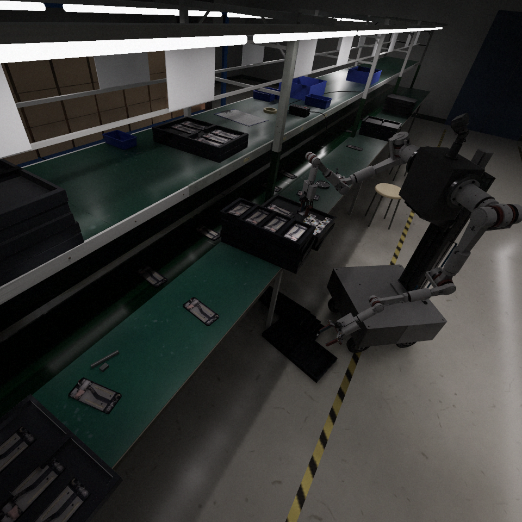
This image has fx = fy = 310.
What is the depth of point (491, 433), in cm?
184.9
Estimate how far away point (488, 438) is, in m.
1.823
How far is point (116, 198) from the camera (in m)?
1.223
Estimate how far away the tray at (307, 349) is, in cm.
211.0
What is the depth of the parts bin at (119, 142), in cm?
152.3
